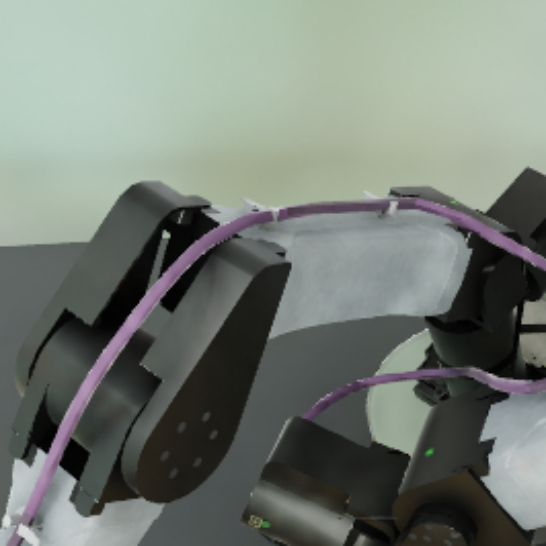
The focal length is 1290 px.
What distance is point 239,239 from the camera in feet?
1.937

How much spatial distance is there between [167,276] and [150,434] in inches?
2.75

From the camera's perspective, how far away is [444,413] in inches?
27.13

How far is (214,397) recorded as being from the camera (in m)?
0.589

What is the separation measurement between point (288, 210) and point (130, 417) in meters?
0.130

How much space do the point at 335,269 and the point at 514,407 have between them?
114 mm

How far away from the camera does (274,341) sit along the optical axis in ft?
3.773

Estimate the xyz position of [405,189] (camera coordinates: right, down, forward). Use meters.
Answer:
(0.078, -0.049, 0.761)

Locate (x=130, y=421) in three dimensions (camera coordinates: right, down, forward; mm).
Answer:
(-63, 66, 574)

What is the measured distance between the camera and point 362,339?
114.9 centimetres

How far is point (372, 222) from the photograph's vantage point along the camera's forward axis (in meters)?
0.687

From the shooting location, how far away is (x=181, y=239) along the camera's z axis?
2.059ft

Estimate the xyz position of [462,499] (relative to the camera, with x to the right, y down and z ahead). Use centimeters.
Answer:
(9.6, 11.4, 64.6)

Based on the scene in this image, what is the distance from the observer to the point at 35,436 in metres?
0.616

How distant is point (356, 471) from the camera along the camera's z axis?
0.710 meters

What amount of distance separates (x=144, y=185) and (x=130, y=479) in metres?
0.140
